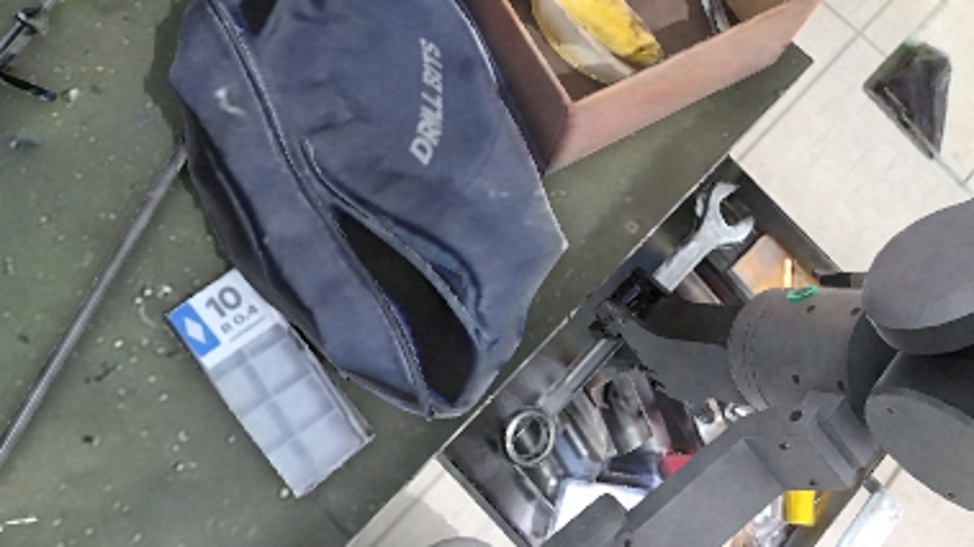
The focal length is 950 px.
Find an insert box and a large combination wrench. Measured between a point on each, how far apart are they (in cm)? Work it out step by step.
Insert box: at (286, 425), depth ≈ 40.0 cm
Large combination wrench: at (553, 404), depth ≈ 52.8 cm
Offset across the image ≈ 11.1 cm
Depth offset = 52.8 - 40.0 = 12.8 cm
Straight-line distance = √(offset across the image² + depth offset²) = √(11.1² + 12.8²) = 16.9 cm
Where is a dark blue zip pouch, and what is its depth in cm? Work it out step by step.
Location: (335, 142)
Edge pixels: (218, 240), (508, 111)
Size in the image = √((508 - 218)² + (240 - 111)²) = 317 px
Actual size ≈ 14.1 cm
Depth = focal length · actual size / size in the image = 950 · 14.1 / 317 = 42.3 cm
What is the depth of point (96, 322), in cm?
41.2
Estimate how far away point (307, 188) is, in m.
0.397
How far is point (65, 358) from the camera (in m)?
0.400
